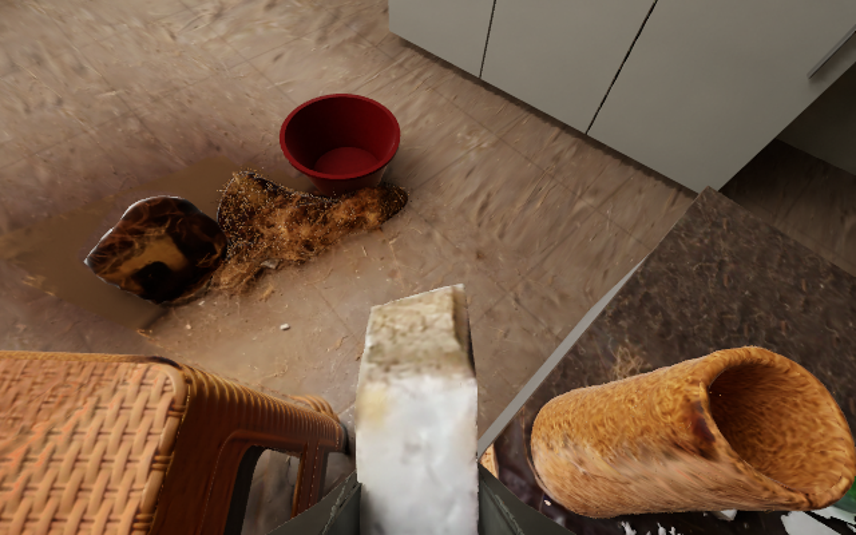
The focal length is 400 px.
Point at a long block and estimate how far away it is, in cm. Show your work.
Pixel: (425, 393)
Edge pixels: (354, 411), (477, 409)
Span in the image = sqrt((477 - 354)**2 + (411 - 409)**2) = 123 px
Real span ~ 3.4 cm
Depth = focal length * real span / span in the image = 400 * 3.4 / 123 = 11.1 cm
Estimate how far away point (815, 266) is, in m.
0.559
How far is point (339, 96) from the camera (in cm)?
110.8
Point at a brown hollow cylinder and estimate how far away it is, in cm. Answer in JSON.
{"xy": [633, 428], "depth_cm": 25.3}
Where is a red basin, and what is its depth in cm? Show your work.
Pixel: (340, 129)
Edge pixels: (302, 103), (382, 175)
Span in the image = sqrt((382 - 302)**2 + (175 - 103)**2) = 108 px
Real span ~ 29.5 cm
Depth = focal length * real span / span in the image = 400 * 29.5 / 108 = 109.3 cm
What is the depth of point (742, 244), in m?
0.570
